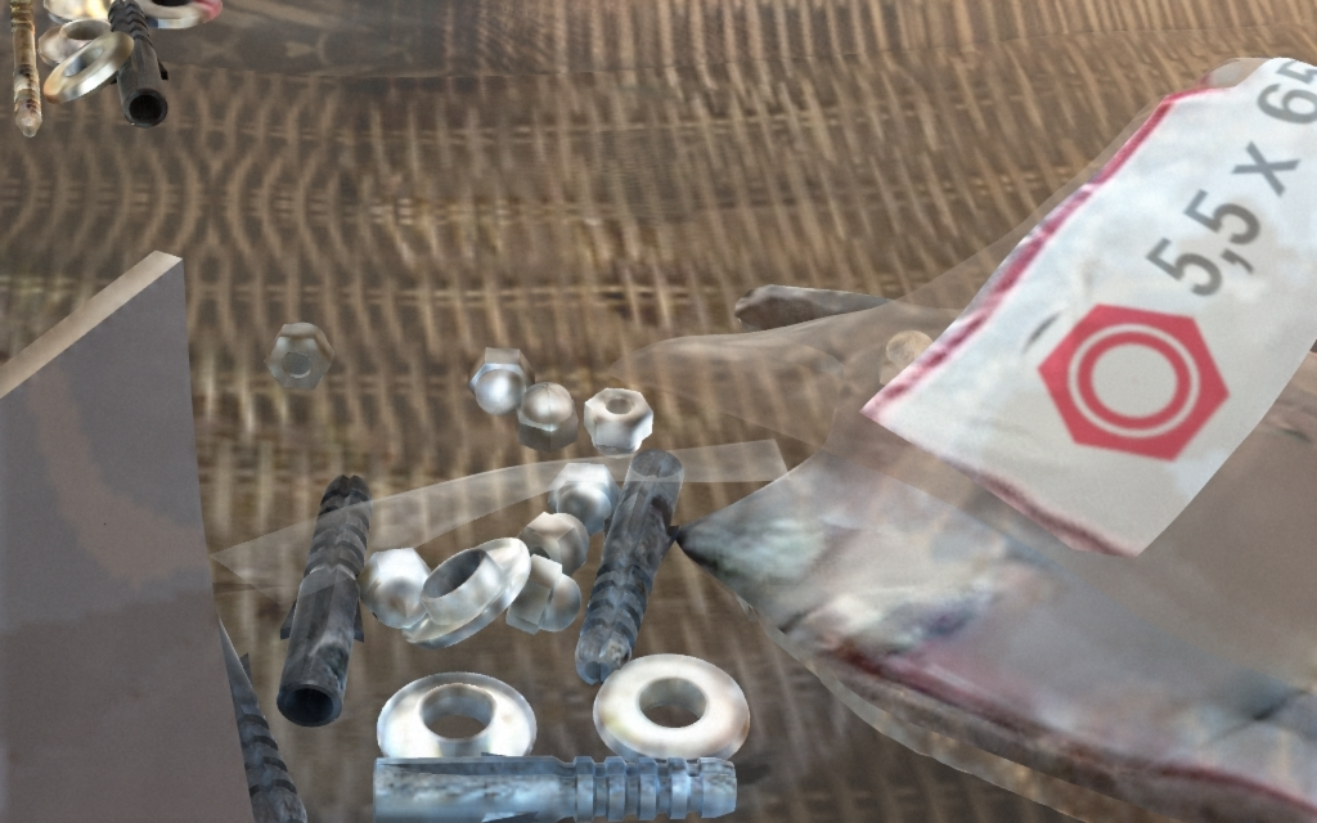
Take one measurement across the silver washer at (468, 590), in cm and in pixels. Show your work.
Physical span ≈ 2.5 cm
Edge pixels: (414, 645), (519, 540)
Span in the image = sqrt((519 - 414)^2 + (645 - 540)^2) = 148 px
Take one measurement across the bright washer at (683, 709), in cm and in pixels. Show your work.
Physical span ≈ 2.4 cm
Edge pixels: (593, 709), (748, 709)
Span in the image = 748 - 593 = 155 px
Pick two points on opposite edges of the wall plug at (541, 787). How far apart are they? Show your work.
Physical span ≈ 5.3 cm
Edge pixels: (372, 787), (736, 787)
Span in the image = 736 - 372 = 364 px
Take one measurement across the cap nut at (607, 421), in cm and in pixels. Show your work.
Physical span ≈ 1.3 cm
Edge pixels: (583, 421), (652, 421)
Span in the image = 652 - 583 = 69 px
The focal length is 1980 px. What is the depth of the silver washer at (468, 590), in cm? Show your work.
Distance = focal length * physical span / span in the image = 1980 * 2.5 / 148 = 33.4 cm
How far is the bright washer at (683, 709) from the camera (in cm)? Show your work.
Distance = focal length * physical span / span in the image = 1980 * 2.4 / 155 = 30.7 cm
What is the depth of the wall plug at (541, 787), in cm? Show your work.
Distance = focal length * physical span / span in the image = 1980 * 5.3 / 364 = 28.8 cm
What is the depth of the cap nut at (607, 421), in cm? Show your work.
Distance = focal length * physical span / span in the image = 1980 * 1.3 / 69 = 37.3 cm
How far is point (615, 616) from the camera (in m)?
0.317
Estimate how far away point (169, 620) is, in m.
0.190
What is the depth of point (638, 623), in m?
0.321
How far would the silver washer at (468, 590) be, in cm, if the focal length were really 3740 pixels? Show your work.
Distance = focal length * physical span / span in the image = 3740 * 2.5 / 148 = 63.2 cm
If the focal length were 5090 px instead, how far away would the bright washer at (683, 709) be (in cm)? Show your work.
Distance = focal length * physical span / span in the image = 5090 * 2.4 / 155 = 78.8 cm
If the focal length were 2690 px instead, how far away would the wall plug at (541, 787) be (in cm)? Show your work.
Distance = focal length * physical span / span in the image = 2690 * 5.3 / 364 = 39.2 cm
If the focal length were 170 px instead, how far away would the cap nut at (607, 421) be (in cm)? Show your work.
Distance = focal length * physical span / span in the image = 170 * 1.3 / 69 = 3.2 cm
